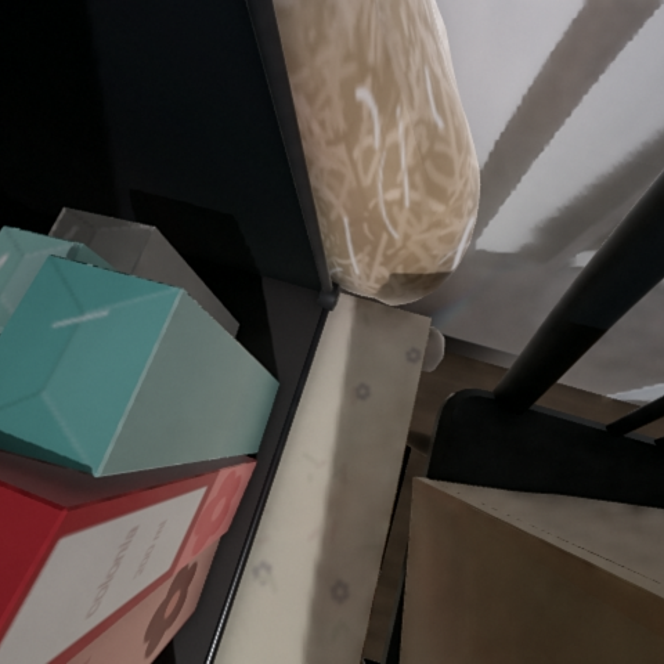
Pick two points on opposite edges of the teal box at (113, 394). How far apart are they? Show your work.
Physical size ≈ 5.9 cm
Edge pixels: (92, 475), (144, 278)
Apparent size = √((144 - 92)² + (475 - 278)²) = 204 px
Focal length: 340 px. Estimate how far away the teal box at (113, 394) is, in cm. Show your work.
Distance from the camera = focal length · physical size / apparent size = 340 · 5.9 / 204 = 9.8 cm
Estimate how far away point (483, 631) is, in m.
0.131
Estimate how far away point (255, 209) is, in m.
0.226
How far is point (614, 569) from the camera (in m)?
0.083
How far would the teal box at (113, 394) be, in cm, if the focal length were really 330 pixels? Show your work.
Distance from the camera = focal length · physical size / apparent size = 330 · 5.9 / 204 = 9.5 cm
